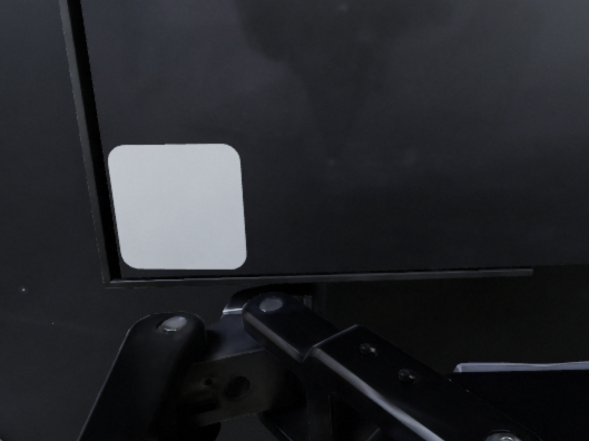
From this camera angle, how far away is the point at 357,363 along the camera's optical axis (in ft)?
0.293

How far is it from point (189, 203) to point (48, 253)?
0.370ft

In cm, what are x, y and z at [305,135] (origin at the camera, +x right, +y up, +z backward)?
(0.3, 1.7, -11.2)

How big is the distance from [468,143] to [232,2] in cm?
5.2

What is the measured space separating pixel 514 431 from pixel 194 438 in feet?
0.218

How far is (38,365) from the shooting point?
0.224 meters

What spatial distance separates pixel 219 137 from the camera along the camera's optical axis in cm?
11.4

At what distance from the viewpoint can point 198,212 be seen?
11.9cm

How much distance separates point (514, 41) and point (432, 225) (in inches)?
1.53

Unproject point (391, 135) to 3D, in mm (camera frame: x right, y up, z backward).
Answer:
(19, 17, -110)

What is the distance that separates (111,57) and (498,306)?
14.9 cm

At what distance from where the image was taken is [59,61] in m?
0.192

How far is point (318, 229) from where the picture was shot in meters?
0.117

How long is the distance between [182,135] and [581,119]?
0.256ft

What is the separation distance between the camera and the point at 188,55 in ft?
0.362

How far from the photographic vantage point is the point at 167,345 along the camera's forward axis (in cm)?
10.7

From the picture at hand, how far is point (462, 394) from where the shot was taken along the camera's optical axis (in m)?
0.080

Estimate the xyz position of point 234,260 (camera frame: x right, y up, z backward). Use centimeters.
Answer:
(-1.2, -0.8, -12.1)
